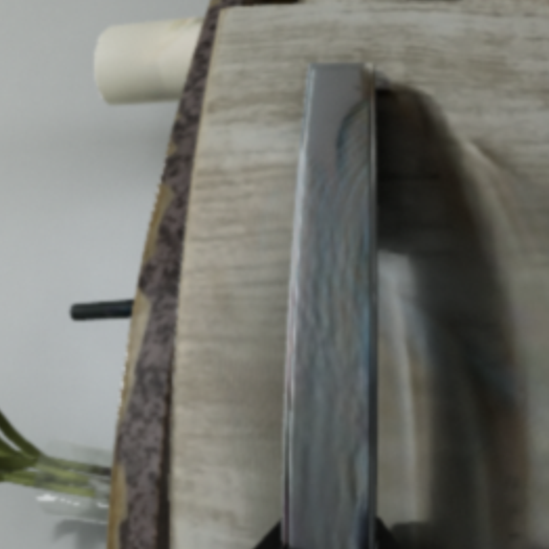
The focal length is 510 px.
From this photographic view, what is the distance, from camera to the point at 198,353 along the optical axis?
0.150m

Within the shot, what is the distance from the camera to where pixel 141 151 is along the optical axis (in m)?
0.720

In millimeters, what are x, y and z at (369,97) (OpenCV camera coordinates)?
(28, -55, 149)

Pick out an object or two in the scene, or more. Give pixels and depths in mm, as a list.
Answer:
- green plant stems (26,457): 453 mm

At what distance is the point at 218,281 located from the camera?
156 mm

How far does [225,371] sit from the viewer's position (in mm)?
148

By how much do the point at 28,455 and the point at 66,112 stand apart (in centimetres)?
55.5

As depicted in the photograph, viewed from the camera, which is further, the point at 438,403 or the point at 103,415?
the point at 103,415

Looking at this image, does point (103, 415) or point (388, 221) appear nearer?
point (388, 221)

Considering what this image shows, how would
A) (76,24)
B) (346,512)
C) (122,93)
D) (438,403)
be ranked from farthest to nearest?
1. (76,24)
2. (122,93)
3. (438,403)
4. (346,512)

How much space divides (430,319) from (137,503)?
10.4cm

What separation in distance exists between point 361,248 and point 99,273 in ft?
1.940

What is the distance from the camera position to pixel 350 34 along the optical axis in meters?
0.178

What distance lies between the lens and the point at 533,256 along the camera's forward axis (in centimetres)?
14.3

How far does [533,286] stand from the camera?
14.1cm

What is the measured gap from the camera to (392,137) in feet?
0.531

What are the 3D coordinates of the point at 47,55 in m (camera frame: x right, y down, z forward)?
(-0.440, -0.405, 0.840)

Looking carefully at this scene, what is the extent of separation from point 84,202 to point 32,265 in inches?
4.64
